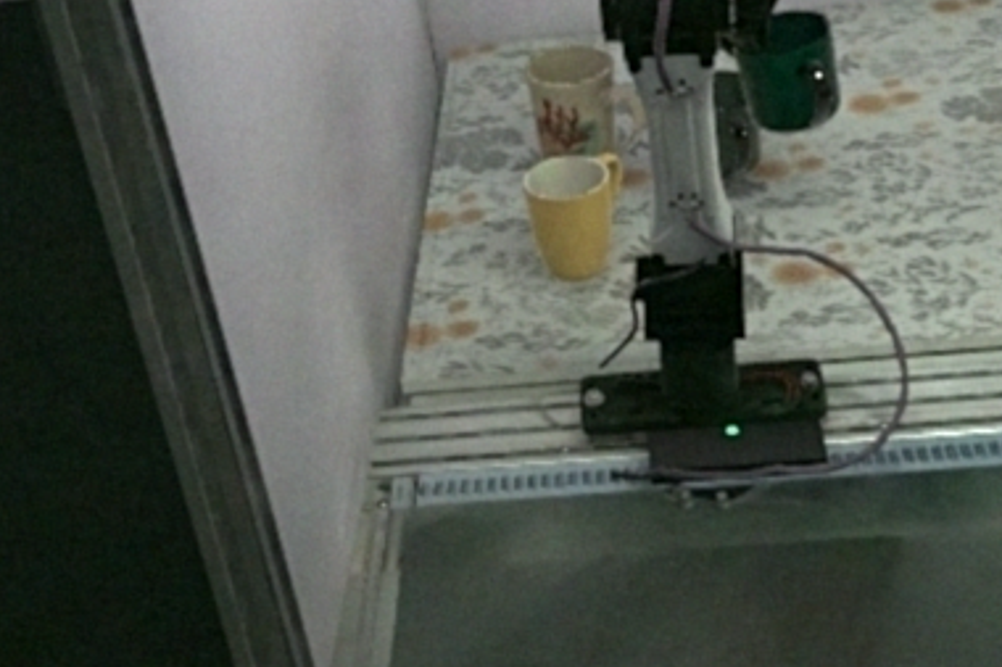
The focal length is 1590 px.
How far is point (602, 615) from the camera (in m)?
1.150
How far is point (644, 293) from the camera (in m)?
1.268
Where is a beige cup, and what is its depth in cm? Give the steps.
Position in the image: (560, 77)
Opposite edges: (532, 111), (632, 91)
Size in pixels = sqrt((632 - 532)^2 + (111 - 91)^2) = 102 px
Actual size ≈ 10.6 cm
Distance = focal length * actual size / size in pixels = 1590 * 10.6 / 102 = 165.2 cm
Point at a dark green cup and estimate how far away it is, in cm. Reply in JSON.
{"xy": [802, 104], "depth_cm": 142.1}
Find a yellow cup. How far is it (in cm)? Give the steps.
Position in the image: (565, 220)
Opposite edges: (570, 155), (578, 282)
Size in pixels = sqrt((578 - 570)^2 + (282 - 155)^2) = 127 px
Actual size ≈ 12.3 cm
Distance = focal length * actual size / size in pixels = 1590 * 12.3 / 127 = 154.0 cm
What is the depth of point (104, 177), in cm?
92.0
